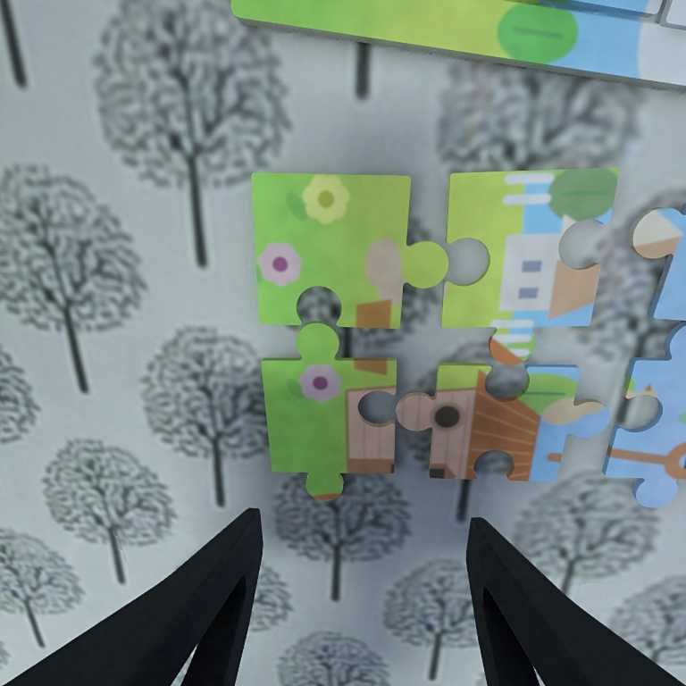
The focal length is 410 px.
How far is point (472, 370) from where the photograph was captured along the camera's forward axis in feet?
0.410

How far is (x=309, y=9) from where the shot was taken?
0.306 feet

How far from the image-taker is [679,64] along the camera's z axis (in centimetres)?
9.3

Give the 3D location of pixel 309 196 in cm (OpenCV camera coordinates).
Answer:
(-0.9, -3.9, 11.0)

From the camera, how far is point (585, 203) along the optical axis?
0.107m

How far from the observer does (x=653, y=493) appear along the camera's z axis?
0.450ft

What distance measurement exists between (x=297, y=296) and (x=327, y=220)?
0.076ft

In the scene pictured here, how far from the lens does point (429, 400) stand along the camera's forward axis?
129mm

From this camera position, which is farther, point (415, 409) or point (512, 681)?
point (415, 409)

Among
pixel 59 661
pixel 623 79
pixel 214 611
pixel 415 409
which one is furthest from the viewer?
pixel 415 409

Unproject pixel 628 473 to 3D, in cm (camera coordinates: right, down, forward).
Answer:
(9.3, 4.3, 13.5)

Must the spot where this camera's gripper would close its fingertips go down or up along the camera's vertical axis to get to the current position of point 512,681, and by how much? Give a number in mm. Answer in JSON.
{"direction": "down", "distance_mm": 17}

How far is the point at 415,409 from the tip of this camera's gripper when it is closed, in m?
0.042

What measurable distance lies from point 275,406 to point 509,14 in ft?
0.387

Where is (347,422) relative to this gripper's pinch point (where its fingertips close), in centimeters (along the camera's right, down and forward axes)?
(-0.4, -2.2, 2.9)

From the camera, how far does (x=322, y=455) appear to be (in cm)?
13.9

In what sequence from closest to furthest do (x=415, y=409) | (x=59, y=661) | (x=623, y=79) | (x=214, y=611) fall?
(x=59, y=661) → (x=214, y=611) → (x=623, y=79) → (x=415, y=409)

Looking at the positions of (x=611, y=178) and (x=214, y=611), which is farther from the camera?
(x=611, y=178)

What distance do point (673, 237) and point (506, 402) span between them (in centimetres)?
6.2

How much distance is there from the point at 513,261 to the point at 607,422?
6.2cm

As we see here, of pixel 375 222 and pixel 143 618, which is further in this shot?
pixel 375 222

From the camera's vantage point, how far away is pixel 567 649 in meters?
0.056

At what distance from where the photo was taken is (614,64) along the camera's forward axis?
0.094 meters

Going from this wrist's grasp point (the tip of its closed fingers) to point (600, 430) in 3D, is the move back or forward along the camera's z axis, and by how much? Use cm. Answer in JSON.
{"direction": "forward", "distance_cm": 2.5}

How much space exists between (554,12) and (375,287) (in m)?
0.073

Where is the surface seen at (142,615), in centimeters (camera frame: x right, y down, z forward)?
(-3.0, 4.1, 6.1)

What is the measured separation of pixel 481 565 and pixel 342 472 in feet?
0.195
